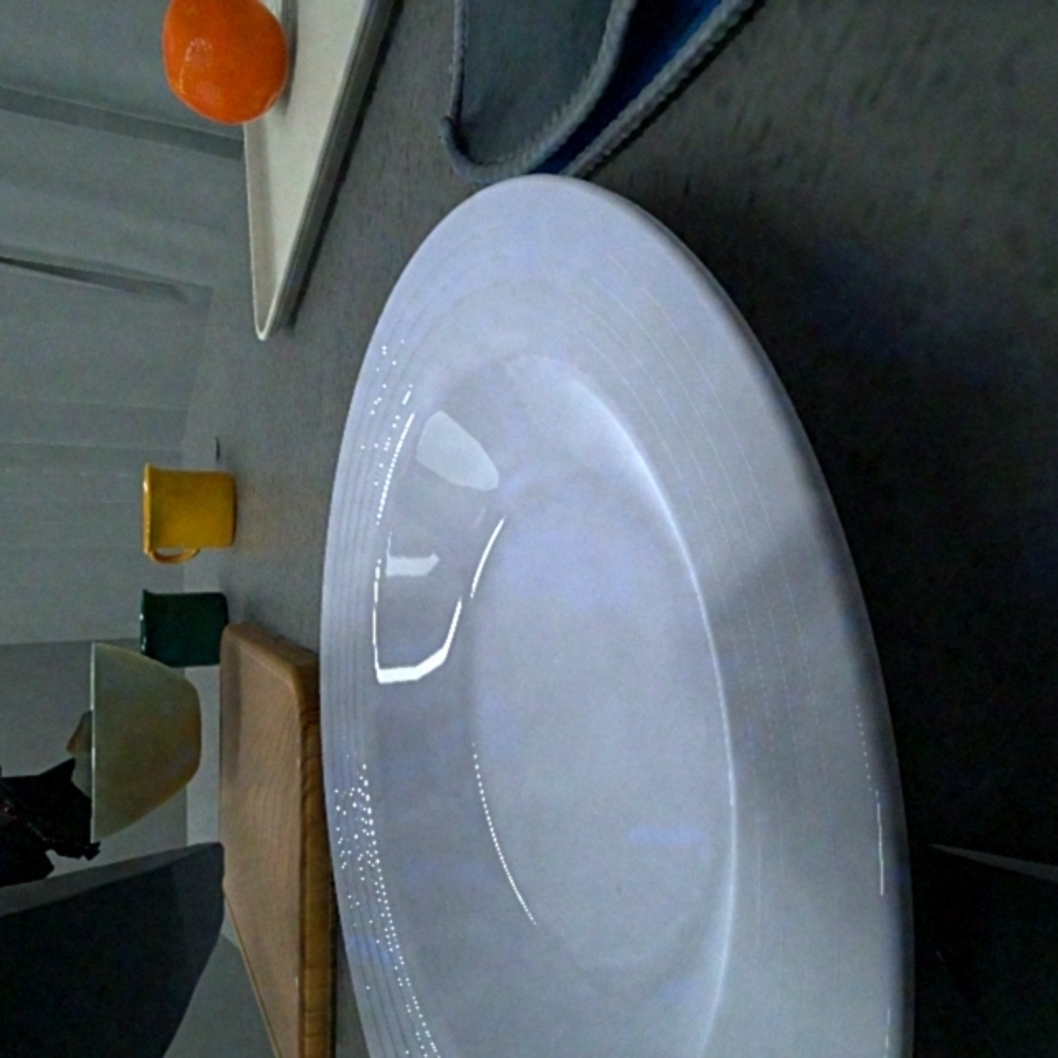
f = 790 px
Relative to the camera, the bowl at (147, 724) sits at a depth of 515 millimetres.
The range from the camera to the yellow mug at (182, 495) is 673 millimetres.
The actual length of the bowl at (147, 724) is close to 106 millimetres.
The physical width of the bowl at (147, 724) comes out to 74 millimetres.
